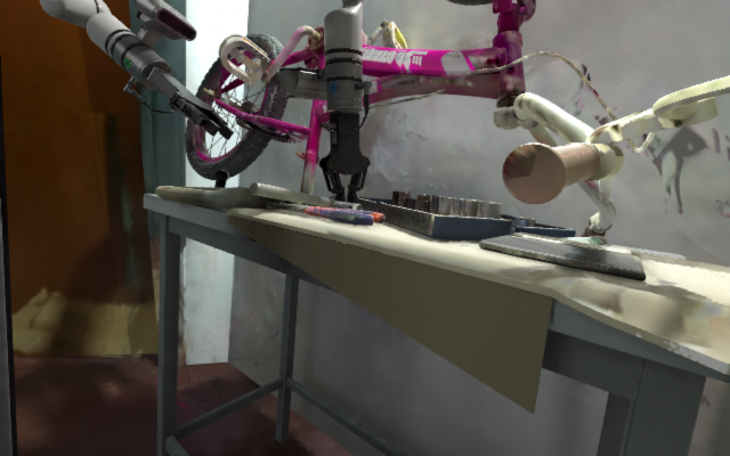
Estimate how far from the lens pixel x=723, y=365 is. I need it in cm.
In this image, the depth of pixel x=723, y=365 is roughly 15.2 cm.
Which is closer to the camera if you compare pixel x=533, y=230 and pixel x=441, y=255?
Measured from the camera, the closer of pixel x=533, y=230 and pixel x=441, y=255 is pixel x=441, y=255.
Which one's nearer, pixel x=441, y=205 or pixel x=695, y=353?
Looking at pixel x=441, y=205 and pixel x=695, y=353, what sits nearer the lens is pixel x=695, y=353.
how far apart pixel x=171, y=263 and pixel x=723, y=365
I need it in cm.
The actual distance between pixel x=171, y=263 and pixel x=723, y=365 is close to 81.2 cm.
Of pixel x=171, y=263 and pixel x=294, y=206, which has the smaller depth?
Measured from the camera, the closer of pixel x=171, y=263 and pixel x=294, y=206 is pixel x=294, y=206.
